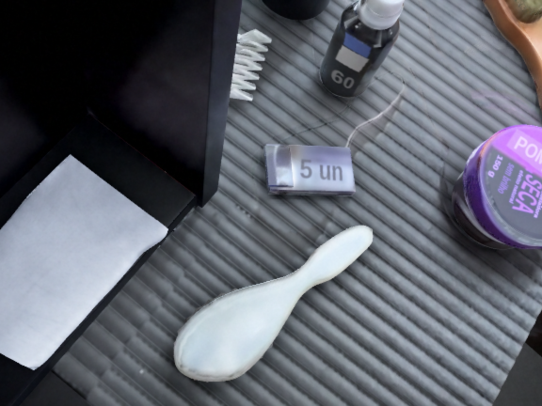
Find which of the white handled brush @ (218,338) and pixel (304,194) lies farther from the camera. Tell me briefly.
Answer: Farther: pixel (304,194)
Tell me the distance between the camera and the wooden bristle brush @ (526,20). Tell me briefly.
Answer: Its depth is about 405 mm.
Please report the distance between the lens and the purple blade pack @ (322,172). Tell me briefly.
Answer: That's 355 mm.
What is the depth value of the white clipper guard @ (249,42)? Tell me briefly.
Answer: Roughly 370 mm.
